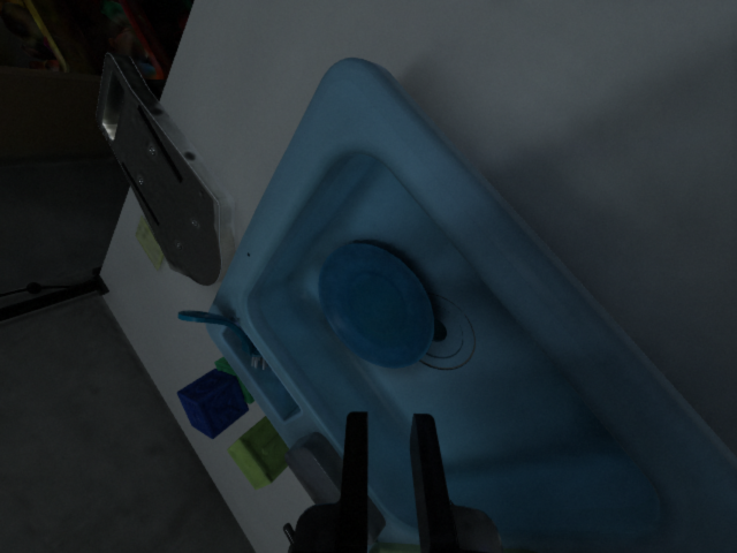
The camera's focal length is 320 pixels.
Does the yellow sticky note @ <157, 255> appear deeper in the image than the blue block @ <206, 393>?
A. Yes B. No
A

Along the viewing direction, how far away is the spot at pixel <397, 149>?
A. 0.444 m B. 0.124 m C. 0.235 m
B

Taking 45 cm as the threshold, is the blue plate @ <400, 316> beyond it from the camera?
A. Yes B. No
B

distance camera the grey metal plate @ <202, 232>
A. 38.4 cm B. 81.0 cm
A

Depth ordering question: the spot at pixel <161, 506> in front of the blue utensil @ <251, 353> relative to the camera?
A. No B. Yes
A

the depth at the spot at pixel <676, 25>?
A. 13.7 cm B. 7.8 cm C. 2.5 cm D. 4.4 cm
A

